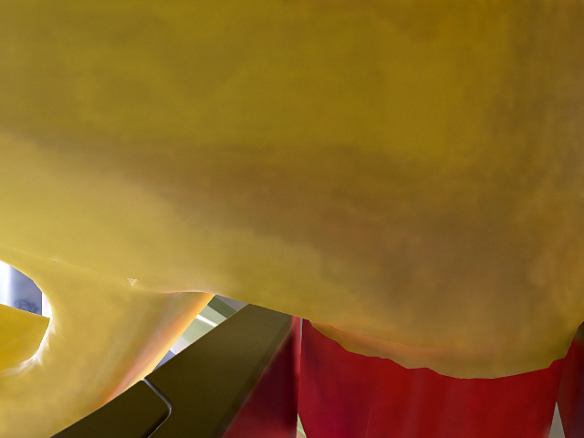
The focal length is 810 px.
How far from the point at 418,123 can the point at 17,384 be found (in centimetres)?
7.6

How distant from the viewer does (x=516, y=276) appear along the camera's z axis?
7.1 centimetres

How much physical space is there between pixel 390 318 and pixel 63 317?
0.146 ft

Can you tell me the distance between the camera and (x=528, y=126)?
62 mm

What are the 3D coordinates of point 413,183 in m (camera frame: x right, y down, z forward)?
(0.010, -0.003, 0.064)

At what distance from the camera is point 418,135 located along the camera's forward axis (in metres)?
0.062

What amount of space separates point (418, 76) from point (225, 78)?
0.59 inches

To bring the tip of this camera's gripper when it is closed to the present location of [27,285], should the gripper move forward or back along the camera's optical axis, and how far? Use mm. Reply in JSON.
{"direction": "forward", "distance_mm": 687}

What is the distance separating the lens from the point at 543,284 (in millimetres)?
73

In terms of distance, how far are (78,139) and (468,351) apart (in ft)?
0.143

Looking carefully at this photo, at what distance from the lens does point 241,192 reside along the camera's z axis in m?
0.067

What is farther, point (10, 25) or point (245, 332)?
point (245, 332)

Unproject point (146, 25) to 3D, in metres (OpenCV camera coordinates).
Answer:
(-0.011, -0.015, 0.064)

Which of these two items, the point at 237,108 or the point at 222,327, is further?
the point at 222,327

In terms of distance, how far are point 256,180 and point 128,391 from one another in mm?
24

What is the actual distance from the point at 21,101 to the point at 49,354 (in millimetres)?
48

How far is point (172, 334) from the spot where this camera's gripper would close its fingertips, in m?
0.034

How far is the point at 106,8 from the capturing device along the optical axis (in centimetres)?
6.4

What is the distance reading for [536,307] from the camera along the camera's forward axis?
0.250ft

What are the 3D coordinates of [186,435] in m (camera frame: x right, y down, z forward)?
(-0.008, 0.017, 0.065)

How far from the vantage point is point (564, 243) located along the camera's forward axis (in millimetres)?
69

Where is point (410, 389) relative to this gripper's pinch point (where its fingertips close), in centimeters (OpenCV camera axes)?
(-0.3, 0.4, -2.4)

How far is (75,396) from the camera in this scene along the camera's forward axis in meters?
0.109

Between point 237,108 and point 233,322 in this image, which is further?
point 233,322
